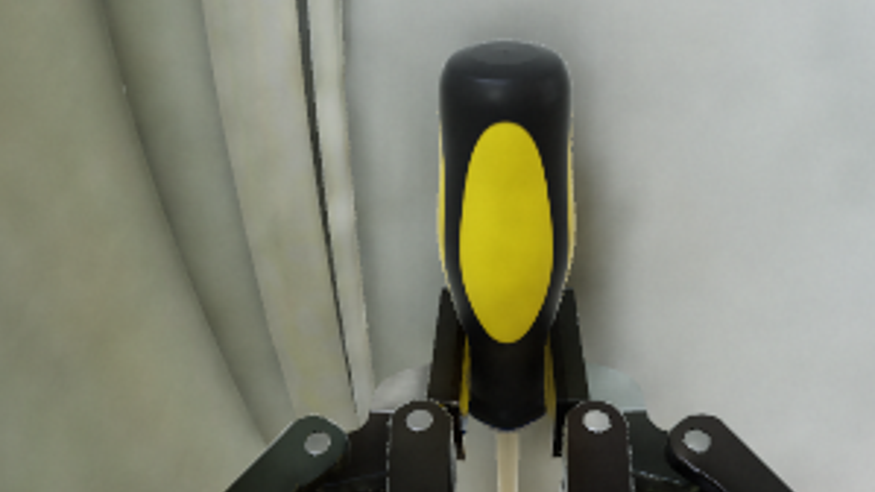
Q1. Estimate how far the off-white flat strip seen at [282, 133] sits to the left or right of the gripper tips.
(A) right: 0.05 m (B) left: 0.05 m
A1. B

